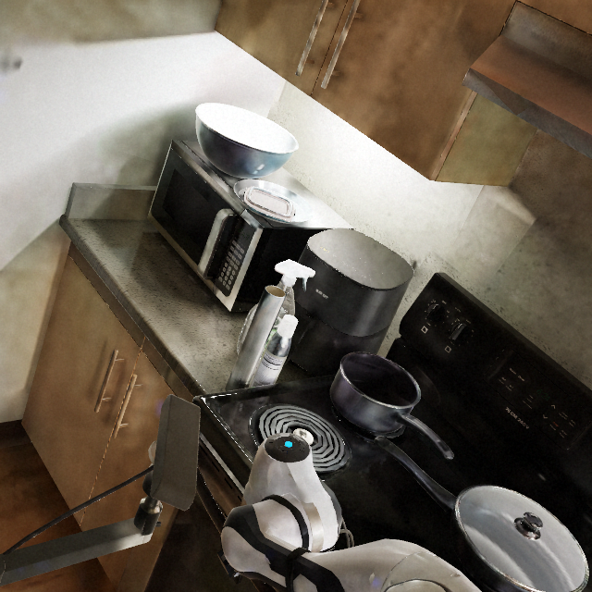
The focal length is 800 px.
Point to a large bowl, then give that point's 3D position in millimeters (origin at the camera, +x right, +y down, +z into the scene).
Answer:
[232, 127], at (-176, -469, 2229)

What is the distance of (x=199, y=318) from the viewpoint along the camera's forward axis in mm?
1986

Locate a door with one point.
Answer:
(80,351)

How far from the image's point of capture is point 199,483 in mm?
1533

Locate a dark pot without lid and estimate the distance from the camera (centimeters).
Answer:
[388,398], 186.9 centimeters

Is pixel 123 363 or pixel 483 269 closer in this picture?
pixel 483 269

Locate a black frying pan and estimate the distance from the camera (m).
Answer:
[460,548], 1.461 m

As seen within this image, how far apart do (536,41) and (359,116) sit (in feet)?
1.445

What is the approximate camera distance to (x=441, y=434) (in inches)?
72.09

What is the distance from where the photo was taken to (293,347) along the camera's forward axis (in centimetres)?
186.5

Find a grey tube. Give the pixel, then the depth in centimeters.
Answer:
(276,302), 164.5 centimeters

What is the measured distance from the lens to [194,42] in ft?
6.951

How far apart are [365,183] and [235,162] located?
1.190 ft

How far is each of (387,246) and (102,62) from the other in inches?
33.74

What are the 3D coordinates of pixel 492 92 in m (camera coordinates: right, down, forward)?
(0.333, -0.345, 1.359)

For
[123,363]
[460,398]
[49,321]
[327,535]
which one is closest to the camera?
[327,535]

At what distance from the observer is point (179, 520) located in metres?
1.665

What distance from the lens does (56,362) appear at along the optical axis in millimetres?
2325

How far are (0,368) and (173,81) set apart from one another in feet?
3.217

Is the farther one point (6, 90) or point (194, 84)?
point (194, 84)

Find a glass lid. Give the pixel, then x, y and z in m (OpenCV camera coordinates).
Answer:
(512, 538), at (0.394, 0.441, 1.459)

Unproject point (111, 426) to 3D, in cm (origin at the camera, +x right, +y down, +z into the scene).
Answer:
(-48.5, 34.4, 211.0)

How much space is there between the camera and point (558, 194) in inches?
68.69
